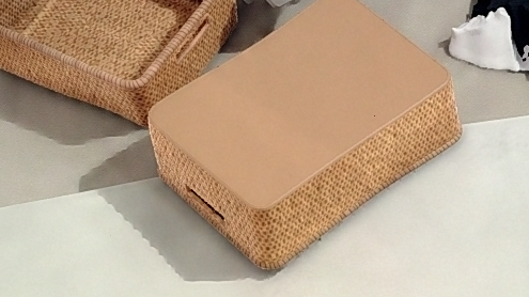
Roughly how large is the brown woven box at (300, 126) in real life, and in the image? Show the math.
Actual span ≈ 41.4 cm
Opposite edges: (191, 205), (416, 44)
Span in the image = √((416 - 191)² + (205 - 44)²) = 277 px
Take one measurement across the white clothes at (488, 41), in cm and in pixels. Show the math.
Actual span ≈ 8.7 cm
Opposite edges: (488, 12), (488, 68)
Span in the image = 68 - 12 = 56 px
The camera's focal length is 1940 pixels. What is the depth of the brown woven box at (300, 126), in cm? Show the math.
Distance = focal length · actual span / span in the image = 1940 · 41.4 / 277 = 289.9 cm
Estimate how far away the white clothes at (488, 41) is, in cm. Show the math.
Distance = focal length · actual span / span in the image = 1940 · 8.7 / 56 = 301.4 cm
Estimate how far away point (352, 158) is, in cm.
280.5
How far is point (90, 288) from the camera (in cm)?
288.0
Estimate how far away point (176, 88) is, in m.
3.064
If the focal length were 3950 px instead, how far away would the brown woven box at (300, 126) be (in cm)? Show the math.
Distance = focal length · actual span / span in the image = 3950 · 41.4 / 277 = 590.4 cm
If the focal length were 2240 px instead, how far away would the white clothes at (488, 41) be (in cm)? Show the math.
Distance = focal length · actual span / span in the image = 2240 · 8.7 / 56 = 348.0 cm
